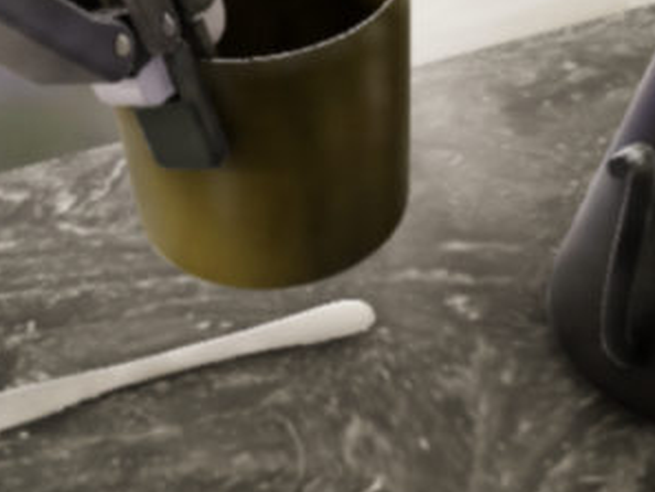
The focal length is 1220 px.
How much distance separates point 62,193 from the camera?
0.599 m

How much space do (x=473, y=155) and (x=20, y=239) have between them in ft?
0.746

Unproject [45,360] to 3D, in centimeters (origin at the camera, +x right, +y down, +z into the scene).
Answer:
(-12.1, 4.9, 52.1)

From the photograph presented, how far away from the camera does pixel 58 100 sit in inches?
33.10

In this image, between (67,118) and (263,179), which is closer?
(263,179)

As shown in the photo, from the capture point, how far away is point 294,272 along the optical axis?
36.6 cm

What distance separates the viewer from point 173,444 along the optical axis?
49.0cm

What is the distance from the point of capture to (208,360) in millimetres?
518

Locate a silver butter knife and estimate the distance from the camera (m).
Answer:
[29, 400], 0.503 m

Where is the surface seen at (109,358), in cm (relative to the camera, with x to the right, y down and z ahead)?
(-9.4, 4.8, 52.2)

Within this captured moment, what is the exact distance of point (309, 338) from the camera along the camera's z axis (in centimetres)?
52.7

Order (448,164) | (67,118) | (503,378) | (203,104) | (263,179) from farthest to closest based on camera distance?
1. (67,118)
2. (448,164)
3. (503,378)
4. (263,179)
5. (203,104)

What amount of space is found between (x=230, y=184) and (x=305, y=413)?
184mm

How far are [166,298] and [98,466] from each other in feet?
0.306

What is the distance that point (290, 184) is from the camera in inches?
13.44

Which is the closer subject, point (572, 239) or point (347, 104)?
point (347, 104)

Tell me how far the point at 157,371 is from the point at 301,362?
0.200 feet

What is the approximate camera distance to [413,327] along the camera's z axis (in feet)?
1.759
